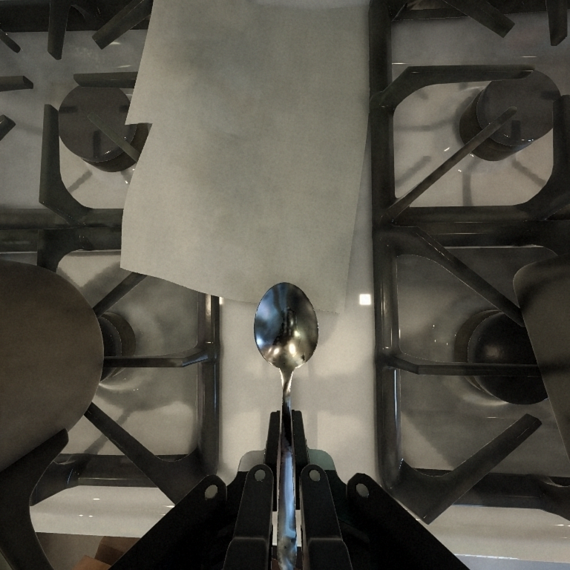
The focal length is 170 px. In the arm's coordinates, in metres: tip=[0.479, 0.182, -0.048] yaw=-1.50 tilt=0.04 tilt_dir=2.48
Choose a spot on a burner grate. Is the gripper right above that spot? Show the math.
Burner grate: pixel (392, 243)
Spot straight below the gripper: (286, 392)
Offset right in the picture ~ 0.091 m
Offset up in the picture ~ 0.134 m
Picture right, in the arm's axes = (cos(yaw), sin(yaw)) = (cos(-1.50), sin(-1.50)) = (0.071, -0.997)
Picture up, in the arm's axes = (-sin(yaw), cos(yaw)) = (0.997, 0.071)
Move = offset right * picture right + offset up * picture up = 0.091 * (0.071, -0.997) + 0.134 * (0.997, 0.071) = (0.140, -0.081) m
New position = tip + move = (0.479, 0.182) + (0.140, -0.081) = (0.619, 0.101) m
Distance to move = sqrt(0.140**2 + (-0.081)**2) = 0.162 m
Lined up (within 0.02 m)? 0.162 >= 0.02, so no
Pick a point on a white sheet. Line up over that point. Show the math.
White sheet: pixel (257, 190)
Spot straight below the gripper: (286, 392)
Offset right in the picture ~ -0.026 m
Offset up in the picture ~ 0.182 m
Picture right, in the arm's axes = (cos(yaw), sin(yaw)) = (cos(-1.50), sin(-1.50)) = (0.071, -0.997)
Picture up, in the arm's axes = (-sin(yaw), cos(yaw)) = (0.997, 0.071)
Move = offset right * picture right + offset up * picture up = -0.026 * (0.071, -0.997) + 0.182 * (0.997, 0.071) = (0.180, 0.039) m
New position = tip + move = (0.479, 0.182) + (0.180, 0.039) = (0.659, 0.221) m
Distance to move = sqrt(0.180**2 + 0.039**2) = 0.184 m
Already lined up (within 0.02 m)? 0.184 >= 0.02, so no
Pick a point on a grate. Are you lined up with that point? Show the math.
Grate: pixel (392, 210)
Spot straight below the gripper: (286, 392)
Offset right in the picture ~ 0.088 m
Offset up in the picture ~ 0.160 m
Picture right, in the arm's axes = (cos(yaw), sin(yaw)) = (cos(-1.50), sin(-1.50)) = (0.071, -0.997)
Picture up, in the arm's axes = (-sin(yaw), cos(yaw)) = (0.997, 0.071)
Move = offset right * picture right + offset up * picture up = 0.088 * (0.071, -0.997) + 0.160 * (0.997, 0.071) = (0.166, -0.076) m
New position = tip + move = (0.479, 0.182) + (0.166, -0.076) = (0.645, 0.106) m
Distance to move = sqrt(0.166**2 + (-0.076)**2) = 0.183 m
Lined up (within 0.02 m)? 0.183 >= 0.02, so no
